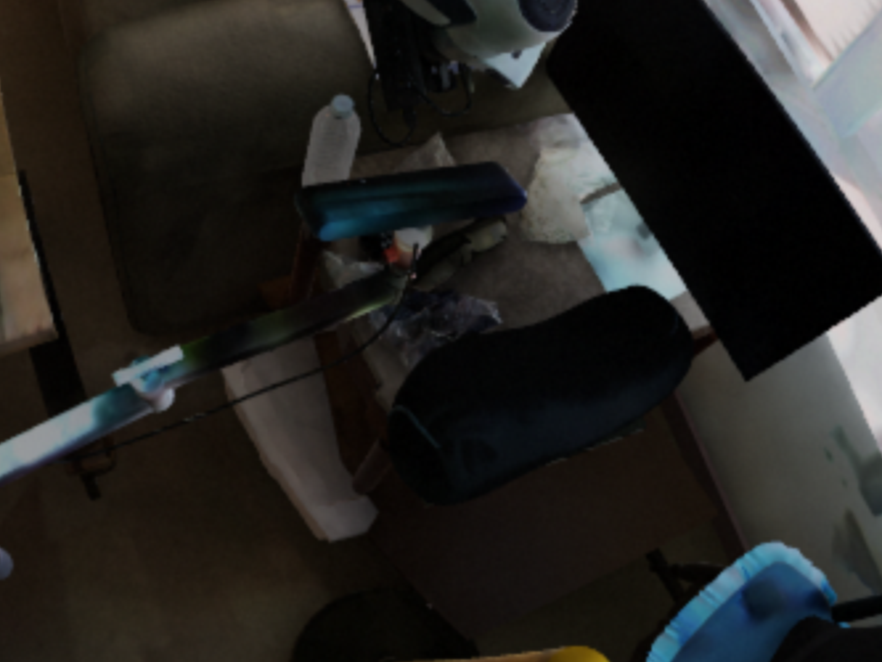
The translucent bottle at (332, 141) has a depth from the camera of 108.5 cm.
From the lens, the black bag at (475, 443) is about 94.0 cm away.
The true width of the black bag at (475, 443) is 17.0 cm.
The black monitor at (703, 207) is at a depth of 112.4 cm.
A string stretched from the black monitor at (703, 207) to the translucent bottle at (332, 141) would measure 48.6 cm.
